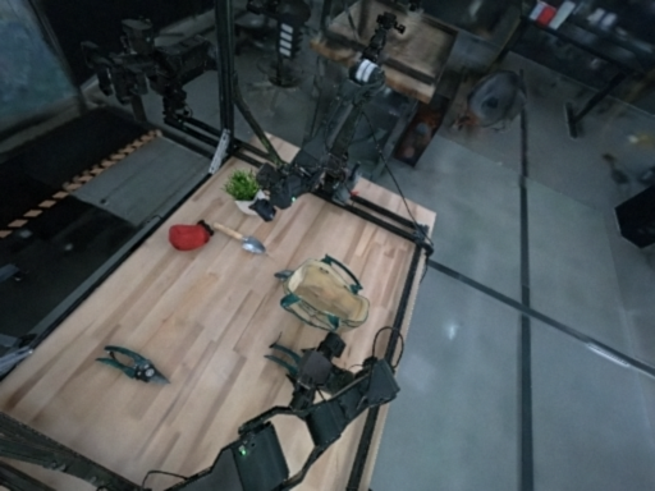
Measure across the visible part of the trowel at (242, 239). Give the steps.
Actual size ≈ 17.2 cm
Opposite edges: (213, 225), (266, 251)
Size in pixels = √((266 - 213)² + (251 - 225)²) = 59 px
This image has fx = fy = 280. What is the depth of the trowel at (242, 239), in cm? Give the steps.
Depth = focal length · actual size / size in pixels = 280 · 17.2 / 59 = 81.6 cm
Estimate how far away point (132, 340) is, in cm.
64.4
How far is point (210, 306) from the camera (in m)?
0.721
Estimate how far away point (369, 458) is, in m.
0.627
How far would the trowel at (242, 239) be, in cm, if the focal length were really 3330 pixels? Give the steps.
Depth = focal length · actual size / size in pixels = 3330 · 17.2 / 59 = 970.8 cm
